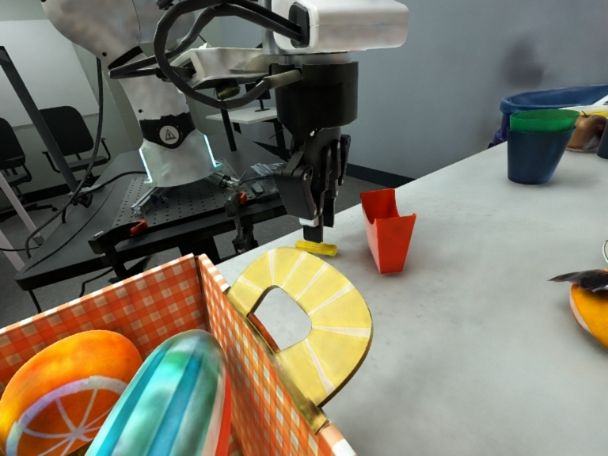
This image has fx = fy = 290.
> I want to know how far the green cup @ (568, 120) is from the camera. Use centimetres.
~38.1 centimeters
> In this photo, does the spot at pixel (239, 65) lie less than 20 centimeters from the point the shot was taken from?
no
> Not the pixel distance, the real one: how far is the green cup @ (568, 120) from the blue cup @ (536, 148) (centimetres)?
~4.5 centimeters
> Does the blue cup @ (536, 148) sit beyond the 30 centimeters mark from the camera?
yes
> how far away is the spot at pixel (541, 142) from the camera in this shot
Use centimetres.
~39.9 centimeters
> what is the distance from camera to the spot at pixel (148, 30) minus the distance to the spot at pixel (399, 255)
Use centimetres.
~26.6 centimeters
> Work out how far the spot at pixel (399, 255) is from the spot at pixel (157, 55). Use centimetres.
~24.5 centimeters
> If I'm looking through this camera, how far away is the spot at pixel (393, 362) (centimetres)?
~21.2 centimeters
